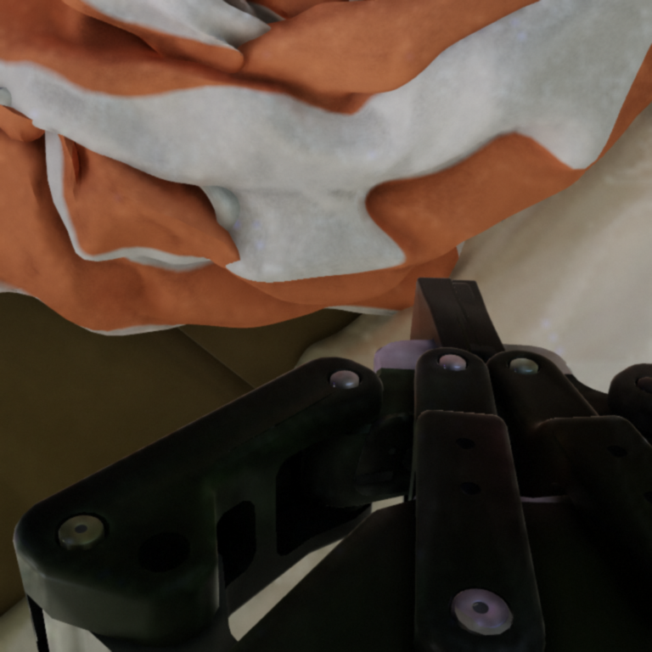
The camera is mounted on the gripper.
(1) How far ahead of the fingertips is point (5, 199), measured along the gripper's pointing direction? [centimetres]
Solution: 27.1 cm
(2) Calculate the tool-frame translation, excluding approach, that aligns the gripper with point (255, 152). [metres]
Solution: Left by 0.058 m / down by 0.012 m
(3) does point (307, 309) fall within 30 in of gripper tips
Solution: Yes
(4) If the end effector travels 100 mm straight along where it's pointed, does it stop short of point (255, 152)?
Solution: Yes
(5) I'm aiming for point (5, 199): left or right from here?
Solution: Left
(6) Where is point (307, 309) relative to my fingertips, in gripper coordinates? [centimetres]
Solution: Left by 3.6 cm / down by 14.7 cm / forward by 32.3 cm
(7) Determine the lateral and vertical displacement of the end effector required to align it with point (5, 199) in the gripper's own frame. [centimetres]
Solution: Left by 20.8 cm / down by 5.3 cm
